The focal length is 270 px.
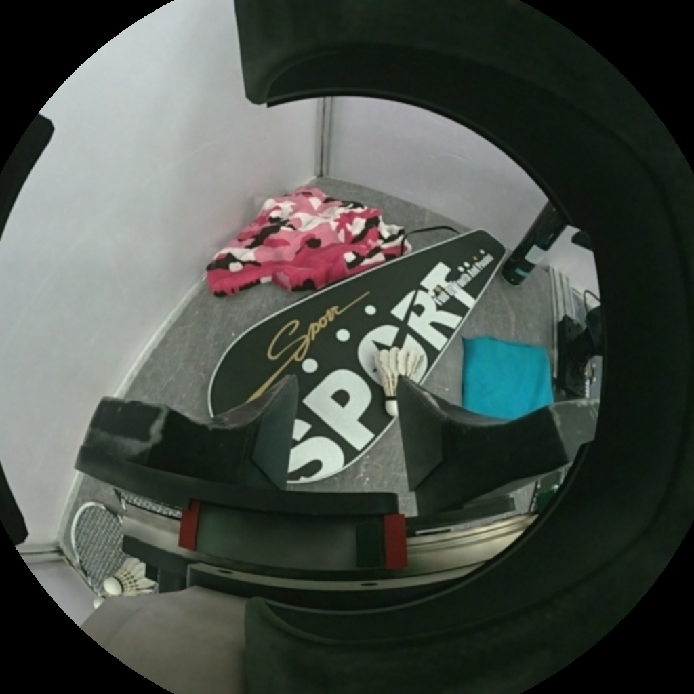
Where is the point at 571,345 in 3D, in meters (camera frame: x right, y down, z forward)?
(0.474, -0.004, 0.424)

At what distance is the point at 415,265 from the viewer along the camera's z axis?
0.465 metres

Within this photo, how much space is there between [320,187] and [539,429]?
753 mm

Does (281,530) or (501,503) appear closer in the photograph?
(281,530)

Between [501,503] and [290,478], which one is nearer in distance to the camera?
[501,503]

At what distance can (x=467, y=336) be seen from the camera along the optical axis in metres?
0.457

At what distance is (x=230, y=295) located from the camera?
452mm

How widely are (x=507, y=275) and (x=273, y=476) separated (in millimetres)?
627

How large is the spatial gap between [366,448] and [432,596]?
0.324 meters

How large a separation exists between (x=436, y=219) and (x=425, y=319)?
365 mm

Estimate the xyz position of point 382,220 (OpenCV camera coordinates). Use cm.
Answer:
(8.2, -29.1, 56.5)

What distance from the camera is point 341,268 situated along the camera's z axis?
43.5 centimetres

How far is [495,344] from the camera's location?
17.45 inches

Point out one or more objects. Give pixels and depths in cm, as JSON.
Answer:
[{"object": "black shuttlecock tube", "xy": [518, 264], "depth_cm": 48.8}, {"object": "badminton racket", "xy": [114, 513], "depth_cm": 24.8}, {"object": "white shuttlecock", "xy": [383, 362], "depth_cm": 32.5}, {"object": "pink camouflage cloth", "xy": [289, 229], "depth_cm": 48.2}]

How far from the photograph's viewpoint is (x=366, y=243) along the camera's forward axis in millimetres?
507

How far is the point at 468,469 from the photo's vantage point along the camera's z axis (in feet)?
0.226

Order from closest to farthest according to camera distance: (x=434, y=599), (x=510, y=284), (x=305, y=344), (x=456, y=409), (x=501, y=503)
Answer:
(x=434, y=599) → (x=501, y=503) → (x=456, y=409) → (x=305, y=344) → (x=510, y=284)

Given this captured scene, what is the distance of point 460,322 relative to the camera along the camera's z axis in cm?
41.8
